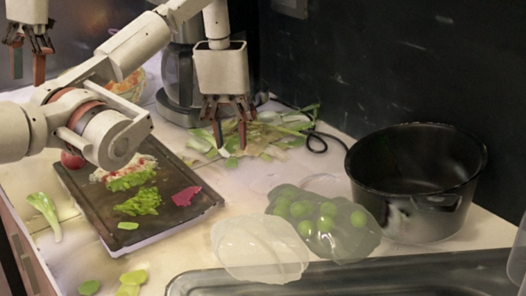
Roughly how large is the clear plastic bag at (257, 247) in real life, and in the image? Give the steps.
Physical size: about 14.2 cm
Opposite edges: (211, 242), (308, 253)
Size in the image = sqrt((308 - 211)^2 + (253 - 242)^2) = 98 px
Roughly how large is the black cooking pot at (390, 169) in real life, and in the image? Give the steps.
Physical size: about 19.4 cm
Opposite edges: (344, 157), (471, 199)
Size in the image = sqrt((471 - 344)^2 + (199 - 157)^2) = 134 px
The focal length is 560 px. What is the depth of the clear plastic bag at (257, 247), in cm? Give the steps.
Distance from the camera = focal length * physical size / size in the image = 560 * 14.2 / 98 = 81.1 cm
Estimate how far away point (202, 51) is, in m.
0.94
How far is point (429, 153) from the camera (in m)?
0.94
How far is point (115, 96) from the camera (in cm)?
67.7
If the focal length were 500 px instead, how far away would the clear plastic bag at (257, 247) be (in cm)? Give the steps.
Distance from the camera = focal length * physical size / size in the image = 500 * 14.2 / 98 = 72.4 cm
